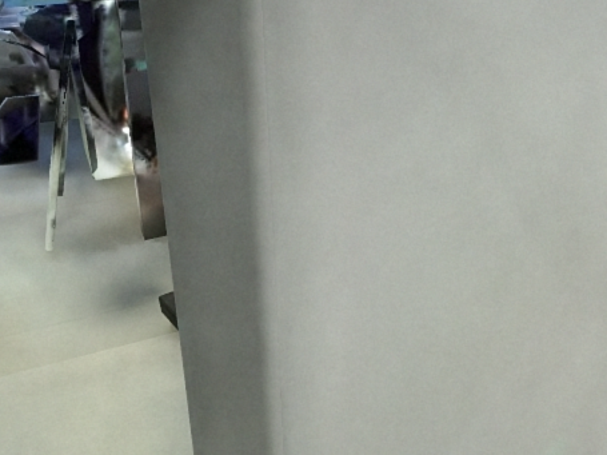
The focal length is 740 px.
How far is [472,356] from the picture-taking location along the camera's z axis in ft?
0.222

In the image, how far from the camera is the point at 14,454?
1.603m

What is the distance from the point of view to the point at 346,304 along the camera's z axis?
49mm

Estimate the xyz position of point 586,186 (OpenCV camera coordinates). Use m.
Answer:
(0.030, -0.004, 0.076)

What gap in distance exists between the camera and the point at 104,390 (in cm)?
174.3

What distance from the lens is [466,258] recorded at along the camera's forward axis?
0.196ft

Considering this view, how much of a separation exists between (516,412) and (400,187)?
4.5 centimetres

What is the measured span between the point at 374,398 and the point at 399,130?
2.1cm

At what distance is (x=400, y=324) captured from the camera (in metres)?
0.055

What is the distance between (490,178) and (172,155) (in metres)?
0.027

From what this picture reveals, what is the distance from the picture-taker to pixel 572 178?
0.072m

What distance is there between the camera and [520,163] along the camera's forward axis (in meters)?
0.062

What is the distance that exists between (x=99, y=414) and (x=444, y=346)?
1716 mm

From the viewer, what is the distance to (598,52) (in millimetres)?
67

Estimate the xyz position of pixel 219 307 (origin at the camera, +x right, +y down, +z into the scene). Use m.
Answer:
(-0.005, 0.005, 0.047)

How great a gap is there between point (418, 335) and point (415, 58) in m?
0.023

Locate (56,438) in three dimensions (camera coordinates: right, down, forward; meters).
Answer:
(-0.482, 0.418, 1.631)
